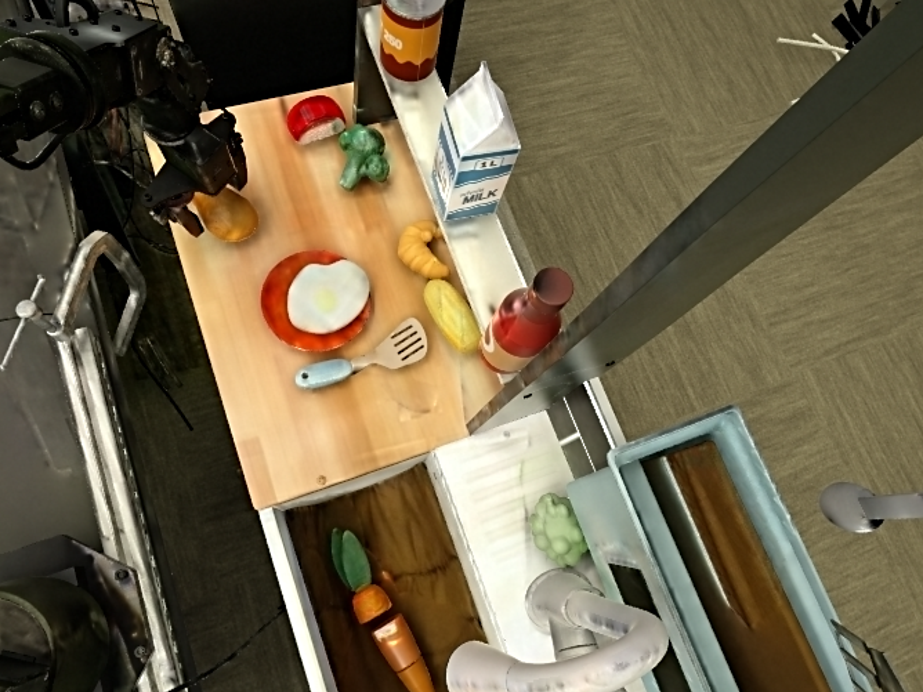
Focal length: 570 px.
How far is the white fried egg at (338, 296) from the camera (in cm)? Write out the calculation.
Real size ≈ 7.2 cm
Opposite edges: (287, 303), (368, 292)
Apparent size = √((368 − 287)² + (303 − 292)²) = 82 px
Distance = focal length × real size ÷ apparent size = 570 × 7.2 ÷ 82 = 50.0 cm
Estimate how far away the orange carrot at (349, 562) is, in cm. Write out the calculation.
Real size ≈ 9.5 cm
Opposite edges: (333, 529), (376, 615)
Apparent size = √((376 − 333)² + (615 − 529)²) = 96 px
Distance = focal length × real size ÷ apparent size = 570 × 9.5 ÷ 96 = 56.4 cm
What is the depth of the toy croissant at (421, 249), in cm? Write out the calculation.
Real size ≈ 5.3 cm
Opposite edges: (416, 221), (427, 277)
Apparent size = √((427 − 416)² + (277 − 221)²) = 57 px
Distance = focal length × real size ÷ apparent size = 570 × 5.3 ÷ 57 = 53.0 cm
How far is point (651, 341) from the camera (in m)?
1.187
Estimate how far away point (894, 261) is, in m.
1.323
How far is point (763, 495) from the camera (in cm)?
36.8
